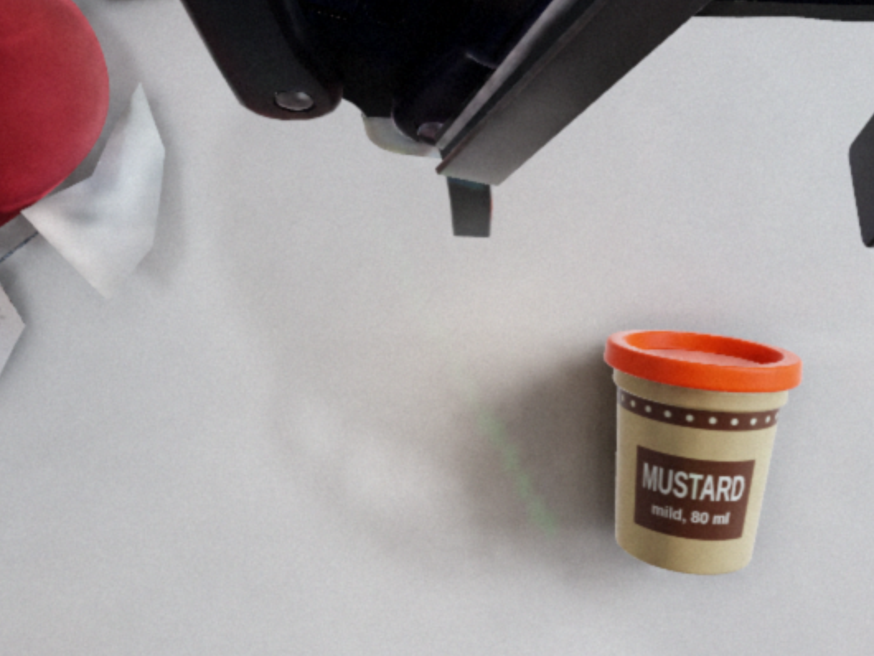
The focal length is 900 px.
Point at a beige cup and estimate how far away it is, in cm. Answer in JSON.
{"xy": [703, 470], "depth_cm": 22.3}
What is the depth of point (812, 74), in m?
0.282
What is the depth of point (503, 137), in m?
0.108
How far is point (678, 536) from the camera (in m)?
0.225
